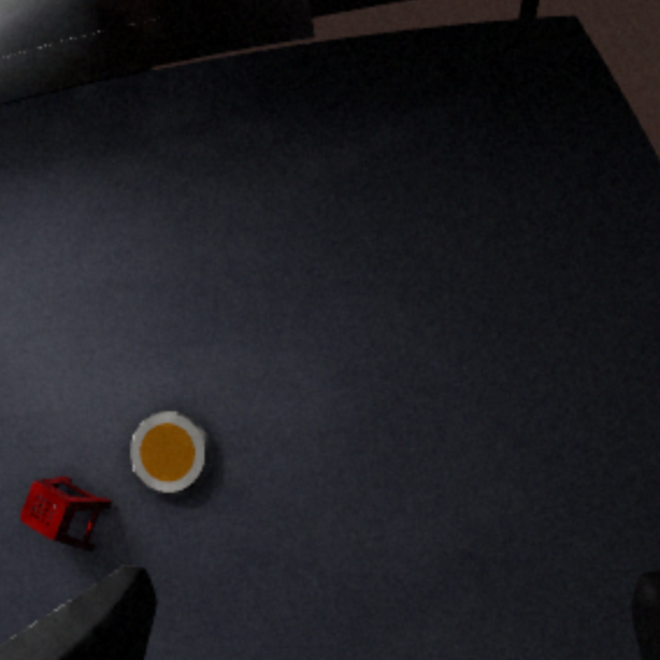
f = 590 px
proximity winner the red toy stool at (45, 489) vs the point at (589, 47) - the red toy stool at (45, 489)
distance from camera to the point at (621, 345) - 32 centimeters
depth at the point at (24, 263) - 39 centimeters
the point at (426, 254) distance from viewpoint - 36 centimeters
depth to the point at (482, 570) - 30 centimeters
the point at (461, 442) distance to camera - 32 centimeters
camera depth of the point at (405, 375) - 34 centimeters
